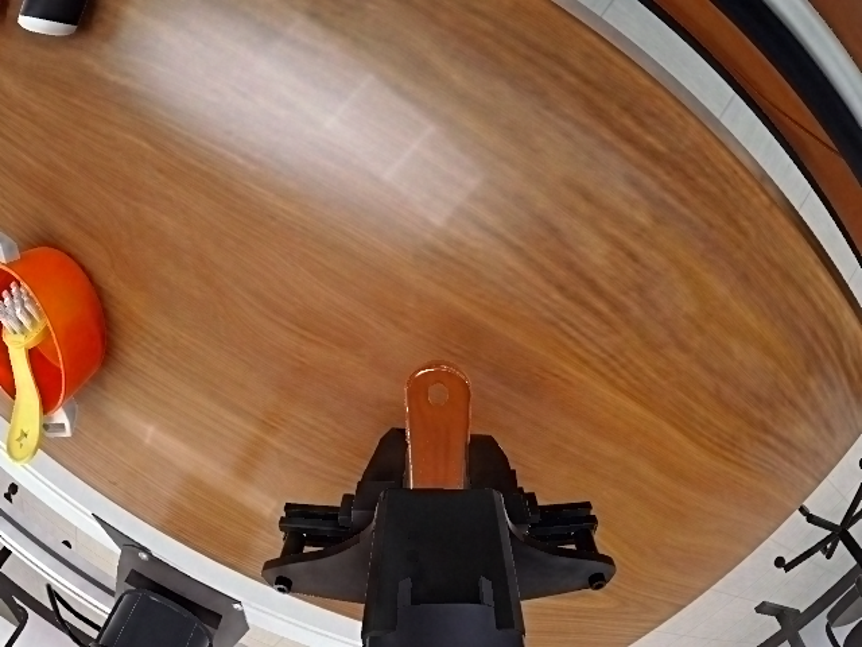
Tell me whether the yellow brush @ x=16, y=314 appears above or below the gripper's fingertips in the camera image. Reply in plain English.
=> In the camera image, the yellow brush @ x=16, y=314 is above the gripper's fingertips.
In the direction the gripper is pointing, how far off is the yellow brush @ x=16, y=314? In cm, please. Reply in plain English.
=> The fingertips would draw even with the yellow brush @ x=16, y=314 after a forward move of 0.7 cm.
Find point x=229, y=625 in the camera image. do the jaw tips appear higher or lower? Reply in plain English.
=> In the camera image, the jaw tips appear higher than point x=229, y=625.
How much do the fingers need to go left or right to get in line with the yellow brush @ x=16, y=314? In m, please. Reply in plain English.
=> To be in line with the yellow brush @ x=16, y=314, the fingertips should slide 0.209 m to the left.
